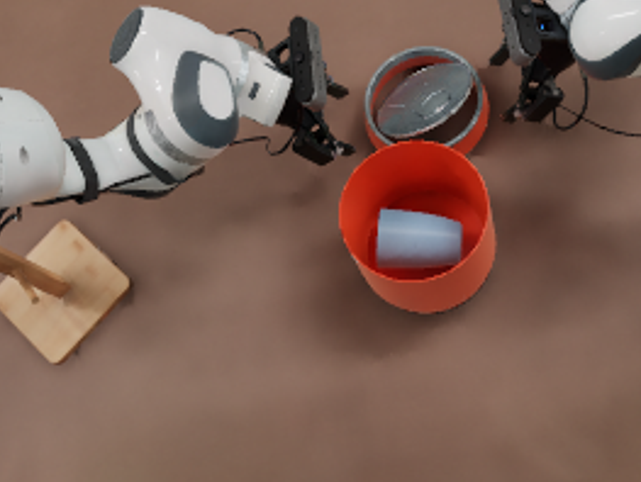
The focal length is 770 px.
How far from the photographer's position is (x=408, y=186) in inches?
41.69

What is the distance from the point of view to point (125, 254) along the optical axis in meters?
1.16

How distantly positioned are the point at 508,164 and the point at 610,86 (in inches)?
7.26

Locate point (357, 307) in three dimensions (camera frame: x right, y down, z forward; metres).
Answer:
(0.051, 0.093, 1.058)

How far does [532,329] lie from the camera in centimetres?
99.5

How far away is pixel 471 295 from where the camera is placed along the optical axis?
100.9 centimetres

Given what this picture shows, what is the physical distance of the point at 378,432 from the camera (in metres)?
1.00

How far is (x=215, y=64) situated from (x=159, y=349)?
428 millimetres

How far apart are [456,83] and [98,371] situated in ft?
2.12

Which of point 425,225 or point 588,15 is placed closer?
point 588,15

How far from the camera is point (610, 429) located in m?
0.93

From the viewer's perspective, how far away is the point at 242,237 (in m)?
1.13

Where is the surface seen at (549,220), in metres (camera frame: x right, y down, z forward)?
(0.313, -0.028, 1.035)

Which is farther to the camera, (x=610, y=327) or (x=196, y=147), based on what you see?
(x=610, y=327)

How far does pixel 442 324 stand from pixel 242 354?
0.915ft

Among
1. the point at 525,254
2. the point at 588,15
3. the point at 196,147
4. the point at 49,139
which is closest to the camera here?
the point at 49,139

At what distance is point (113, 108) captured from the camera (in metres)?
1.25
